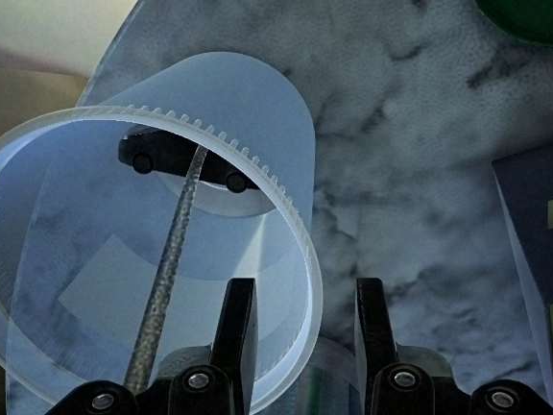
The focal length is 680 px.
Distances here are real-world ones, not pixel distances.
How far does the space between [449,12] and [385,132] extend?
61mm

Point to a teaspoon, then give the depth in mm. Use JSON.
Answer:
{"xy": [151, 339], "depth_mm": 244}

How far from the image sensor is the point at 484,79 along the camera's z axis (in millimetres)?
301

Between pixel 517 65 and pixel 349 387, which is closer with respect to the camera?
pixel 517 65

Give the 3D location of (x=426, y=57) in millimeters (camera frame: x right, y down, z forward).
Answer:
(68, -68, 301)

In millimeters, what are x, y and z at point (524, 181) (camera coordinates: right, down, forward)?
(106, -11, 285)

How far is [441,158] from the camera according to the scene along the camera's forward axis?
1.051ft

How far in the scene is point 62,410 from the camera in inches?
5.19

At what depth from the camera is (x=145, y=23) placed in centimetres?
31.3

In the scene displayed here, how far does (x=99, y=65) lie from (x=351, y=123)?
0.403 ft

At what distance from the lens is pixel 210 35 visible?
31.1cm

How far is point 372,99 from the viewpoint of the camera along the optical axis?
0.313 meters

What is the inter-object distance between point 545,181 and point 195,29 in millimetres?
168

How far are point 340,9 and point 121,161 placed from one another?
0.119 metres

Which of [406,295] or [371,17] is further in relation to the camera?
[406,295]

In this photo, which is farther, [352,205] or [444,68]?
[352,205]

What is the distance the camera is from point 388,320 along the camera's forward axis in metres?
0.159

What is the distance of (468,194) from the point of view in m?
0.326
